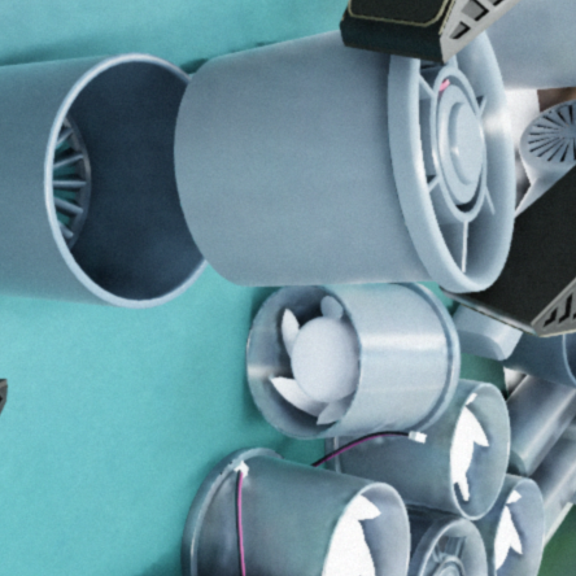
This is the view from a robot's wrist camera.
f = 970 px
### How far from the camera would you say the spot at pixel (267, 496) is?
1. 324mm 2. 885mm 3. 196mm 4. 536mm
1

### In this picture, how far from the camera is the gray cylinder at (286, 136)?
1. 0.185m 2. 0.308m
1

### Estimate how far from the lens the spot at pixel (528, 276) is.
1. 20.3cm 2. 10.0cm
1

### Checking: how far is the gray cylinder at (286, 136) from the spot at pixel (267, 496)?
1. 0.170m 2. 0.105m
1

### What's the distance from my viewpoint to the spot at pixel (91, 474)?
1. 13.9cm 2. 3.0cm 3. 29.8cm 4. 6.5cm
3

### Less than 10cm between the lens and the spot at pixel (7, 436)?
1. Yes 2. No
2

